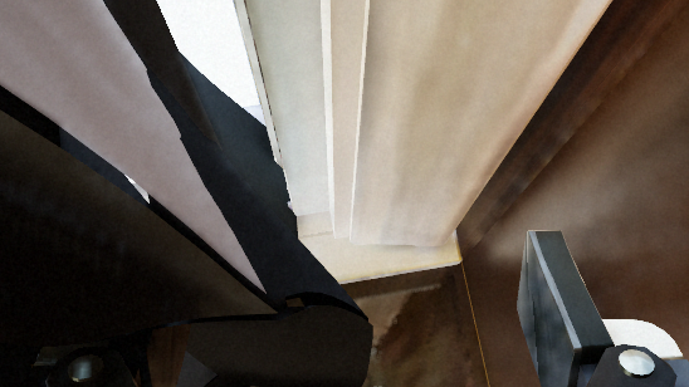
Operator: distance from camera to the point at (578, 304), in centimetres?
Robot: Approximately 13.9 centimetres.
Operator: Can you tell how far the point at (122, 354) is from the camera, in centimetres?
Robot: Approximately 13.0 centimetres.
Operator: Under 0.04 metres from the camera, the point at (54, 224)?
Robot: No.
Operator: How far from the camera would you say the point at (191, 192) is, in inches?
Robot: Approximately 3.3 inches.
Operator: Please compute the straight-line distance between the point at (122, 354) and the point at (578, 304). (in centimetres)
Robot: Approximately 8.0 centimetres.
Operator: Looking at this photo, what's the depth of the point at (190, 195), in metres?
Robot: Approximately 0.083 metres.
